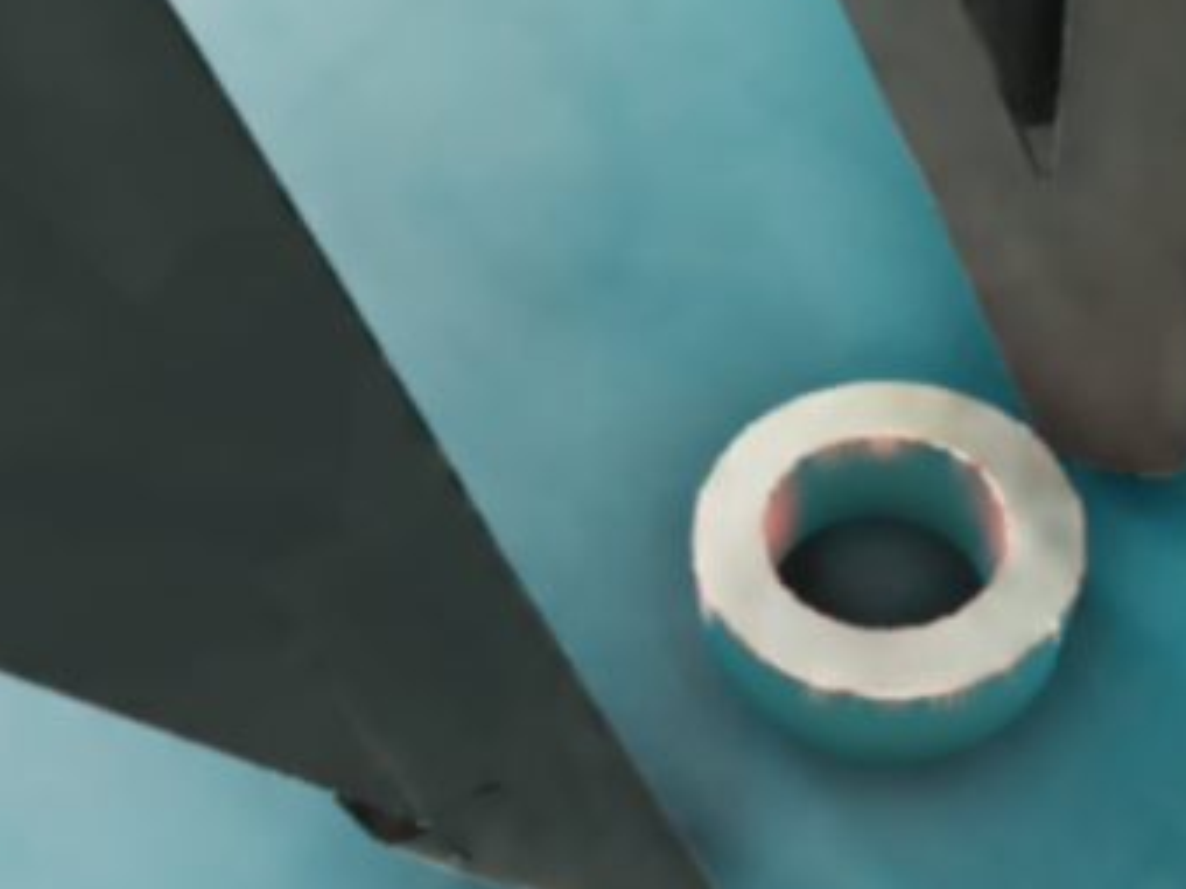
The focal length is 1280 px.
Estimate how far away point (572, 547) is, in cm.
10.2
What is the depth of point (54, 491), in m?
0.04
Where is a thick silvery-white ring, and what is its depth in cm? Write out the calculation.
Location: (1019, 631)
Opposite edges: (696, 572), (1084, 572)
Apparent span = 1084 - 696 = 388 px
Actual span: about 2.4 cm
Depth = focal length * actual span / apparent span = 1280 * 2.4 / 388 = 7.9 cm
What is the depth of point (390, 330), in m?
0.12
